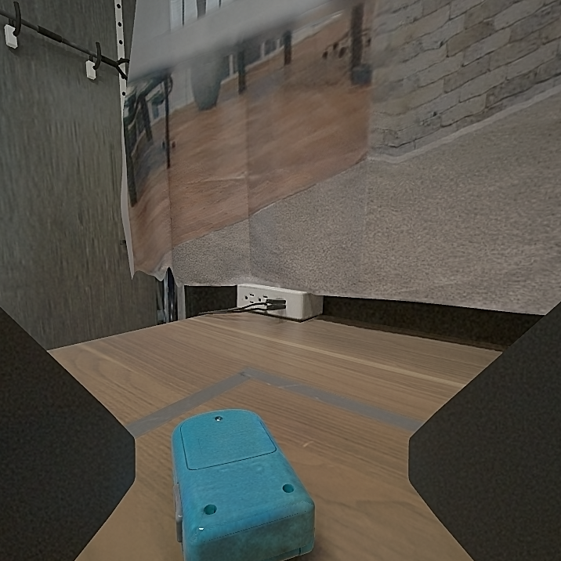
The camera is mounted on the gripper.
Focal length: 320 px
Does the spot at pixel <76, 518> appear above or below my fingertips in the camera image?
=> Below
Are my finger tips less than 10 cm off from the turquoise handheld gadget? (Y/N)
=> Y
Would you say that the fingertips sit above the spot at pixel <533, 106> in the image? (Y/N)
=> N
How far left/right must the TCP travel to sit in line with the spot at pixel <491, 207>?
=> Right 25.1 cm
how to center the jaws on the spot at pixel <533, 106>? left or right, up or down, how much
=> Right 27.3 cm; up 23.8 cm
